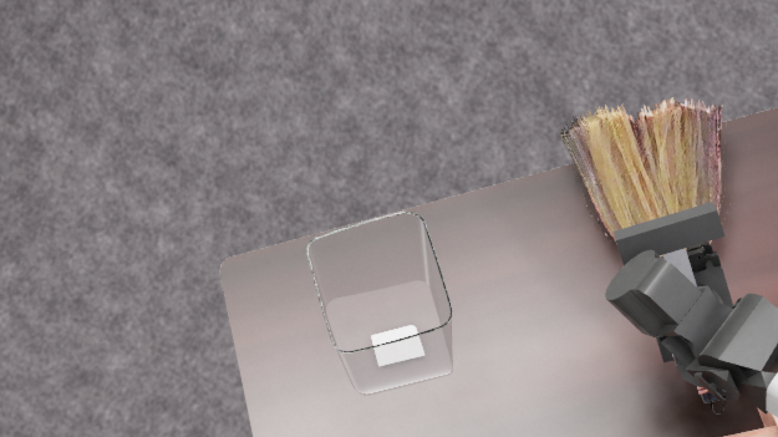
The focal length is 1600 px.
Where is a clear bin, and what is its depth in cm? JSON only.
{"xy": [367, 284], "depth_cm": 163.6}
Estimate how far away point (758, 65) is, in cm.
249.4
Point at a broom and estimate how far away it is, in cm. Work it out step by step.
Location: (652, 182)
Edge pixels: (582, 179), (720, 145)
Size in pixels = √((720 - 582)² + (179 - 145)²) = 142 px
Physical size ≈ 13.9 cm
Depth = focal length · physical size / size in pixels = 1600 · 13.9 / 142 = 156.6 cm
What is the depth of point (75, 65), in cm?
262.5
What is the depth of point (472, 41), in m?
2.563
